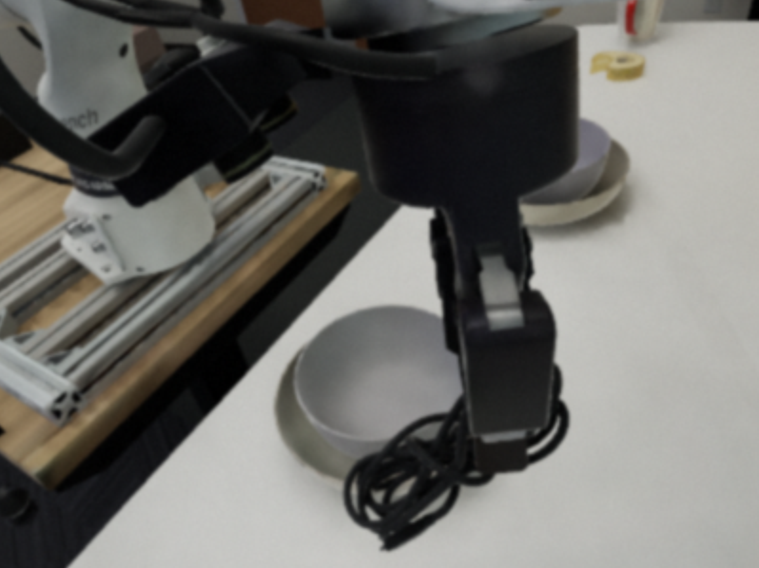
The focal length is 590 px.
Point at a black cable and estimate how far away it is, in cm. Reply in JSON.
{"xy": [461, 462], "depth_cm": 25.9}
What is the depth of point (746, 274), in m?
0.67
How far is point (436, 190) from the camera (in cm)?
18.9
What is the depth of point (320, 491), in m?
0.56
